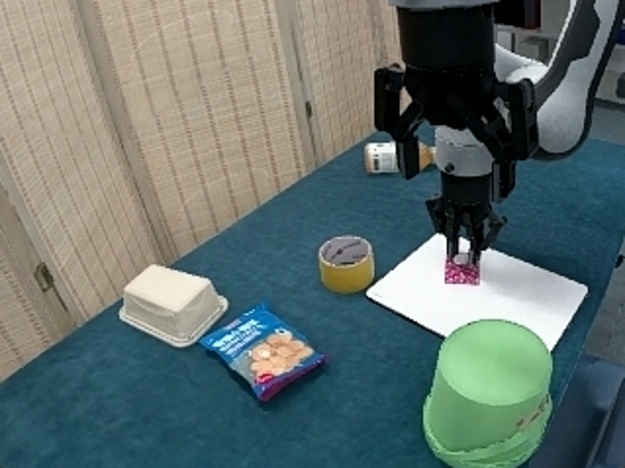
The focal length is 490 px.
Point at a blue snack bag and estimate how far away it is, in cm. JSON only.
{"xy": [267, 355], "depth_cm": 63.2}
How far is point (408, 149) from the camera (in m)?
0.431
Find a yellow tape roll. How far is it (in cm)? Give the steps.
Location: (353, 253)
Endpoints: (320, 268), (371, 260)
Apparent size = √((371 − 320)² + (268 − 260)²) = 52 px
Actual size ≈ 8.0 cm
Distance from the camera = focal length × actual size ÷ apparent size = 490 × 8.0 ÷ 52 = 75.4 cm
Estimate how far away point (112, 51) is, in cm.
99.5
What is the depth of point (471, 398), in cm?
43.2
